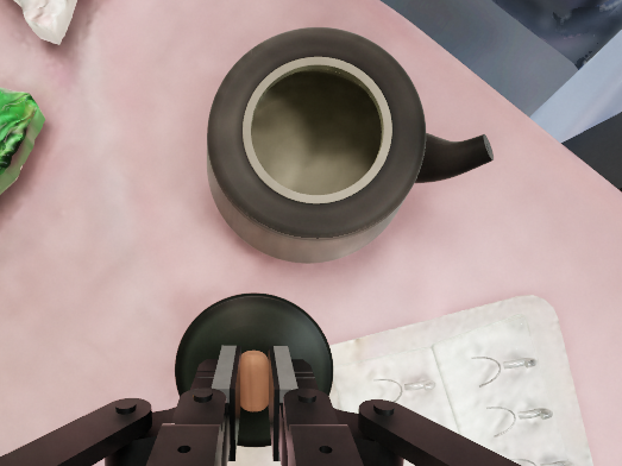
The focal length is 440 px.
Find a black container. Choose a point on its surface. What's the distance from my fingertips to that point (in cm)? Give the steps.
Where the fingertips would meet: at (254, 380), depth: about 15.2 cm
Black container: at (321, 125), depth: about 22.4 cm
Forward = object depth - fingertip depth = 22.4 - 15.2 = 7.2 cm
Right of the fingertips: about 3.4 cm
Down from the fingertips: about -11.2 cm
Total distance = sqrt(forward^2 + right^2 + down^2) = sqrt(7.2^2 + 3.4^2 + (-11.2)^2) = 13.7 cm
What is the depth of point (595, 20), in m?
0.360
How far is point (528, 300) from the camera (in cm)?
21.8
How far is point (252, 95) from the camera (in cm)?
17.4
